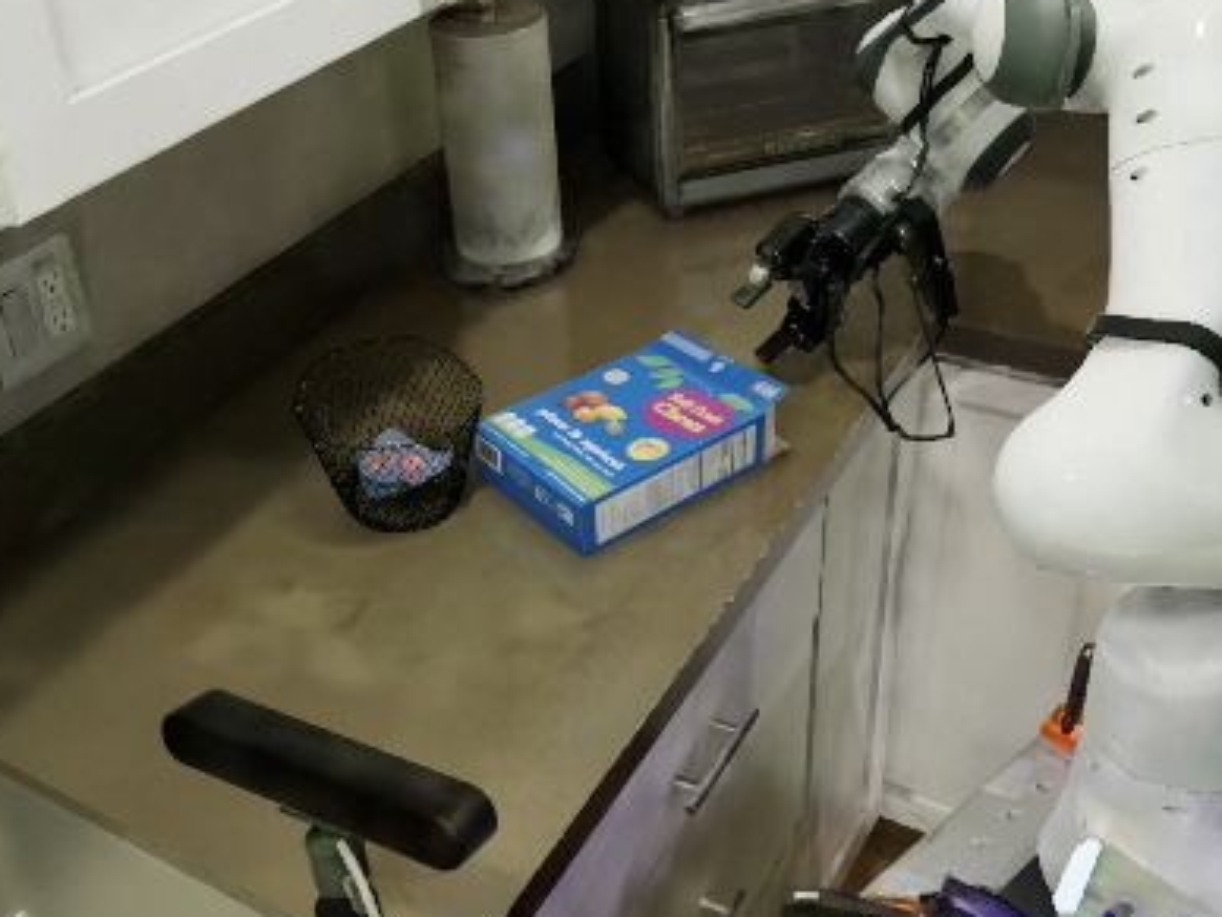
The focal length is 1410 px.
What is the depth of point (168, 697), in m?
1.136
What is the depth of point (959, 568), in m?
1.689
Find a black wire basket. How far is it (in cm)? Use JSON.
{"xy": [398, 527], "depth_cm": 129.7}
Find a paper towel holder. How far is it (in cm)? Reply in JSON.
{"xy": [540, 275], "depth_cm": 167.1}
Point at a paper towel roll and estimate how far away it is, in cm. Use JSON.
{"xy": [511, 171], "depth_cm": 160.5}
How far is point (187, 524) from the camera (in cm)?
133.2
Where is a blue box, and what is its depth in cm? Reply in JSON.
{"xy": [618, 483], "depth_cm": 122.5}
